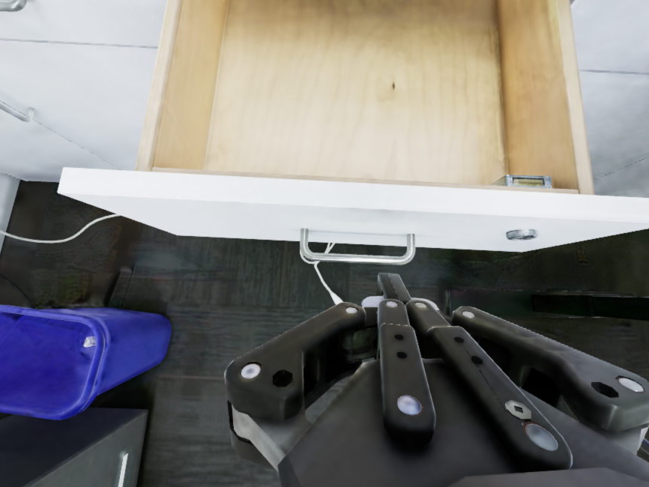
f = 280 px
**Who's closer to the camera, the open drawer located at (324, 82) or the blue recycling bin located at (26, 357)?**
Should be the open drawer.

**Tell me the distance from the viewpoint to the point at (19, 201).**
About 37.6 inches from the camera.

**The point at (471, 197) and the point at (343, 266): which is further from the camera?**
Farther: the point at (343, 266)

